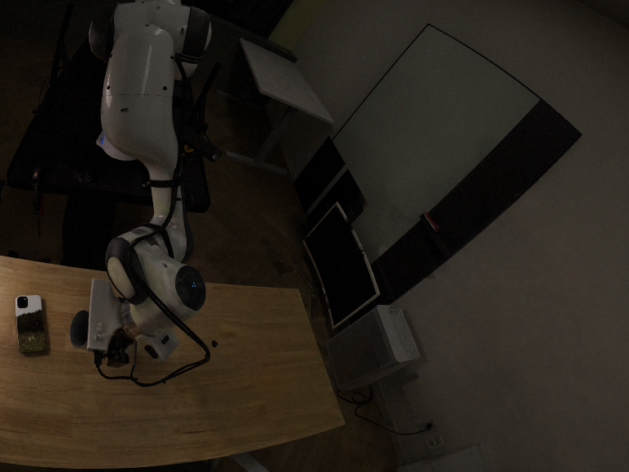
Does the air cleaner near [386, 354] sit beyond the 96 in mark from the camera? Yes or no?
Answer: no
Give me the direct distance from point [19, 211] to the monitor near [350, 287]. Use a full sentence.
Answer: A string stretched from point [19, 211] to the monitor near [350, 287] would measure 79.8 in.
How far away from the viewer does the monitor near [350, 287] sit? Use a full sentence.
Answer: In this image, the depth of the monitor near [350, 287] is roughly 74.6 in.
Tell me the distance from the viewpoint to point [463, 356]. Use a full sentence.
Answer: Point [463, 356] lies at roughly 58.4 in from the camera.
